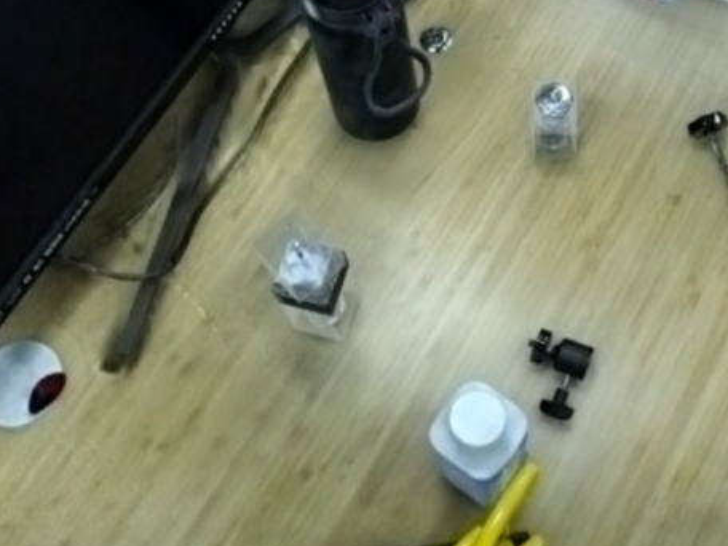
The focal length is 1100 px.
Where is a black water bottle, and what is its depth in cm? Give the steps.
Position in the image: (390, 90)
Edges: (317, 61), (408, 33)
Apparent size = √((408 − 317)² + (61 − 33)²) = 95 px
True size ≈ 7.9 cm
Distance from the camera = focal length × true size / apparent size = 1100 × 7.9 / 95 = 91.5 cm
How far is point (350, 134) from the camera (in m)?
1.010
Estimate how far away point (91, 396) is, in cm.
92.9
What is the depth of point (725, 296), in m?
0.921
